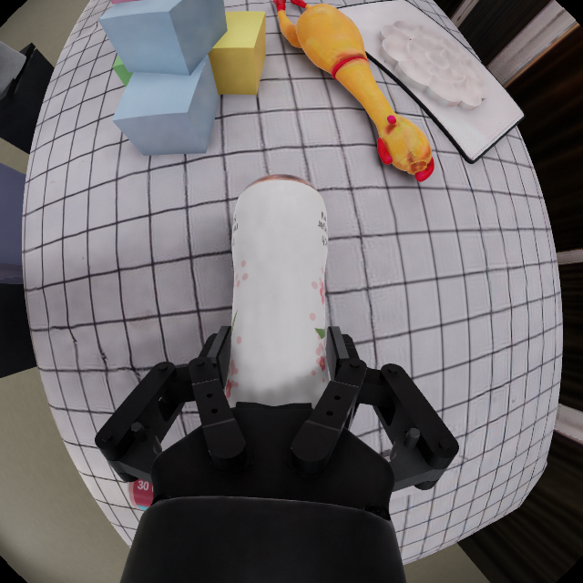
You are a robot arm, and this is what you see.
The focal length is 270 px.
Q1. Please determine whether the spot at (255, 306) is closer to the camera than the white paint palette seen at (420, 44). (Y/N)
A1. Y

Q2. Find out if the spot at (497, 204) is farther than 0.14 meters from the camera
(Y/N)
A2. Y

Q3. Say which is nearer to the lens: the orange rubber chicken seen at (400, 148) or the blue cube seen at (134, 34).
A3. the blue cube

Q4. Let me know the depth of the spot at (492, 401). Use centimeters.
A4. around 25.6 centimeters

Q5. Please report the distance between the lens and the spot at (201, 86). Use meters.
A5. around 0.173 meters

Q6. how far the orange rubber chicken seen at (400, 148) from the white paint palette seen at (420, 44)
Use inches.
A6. around 9.5 inches

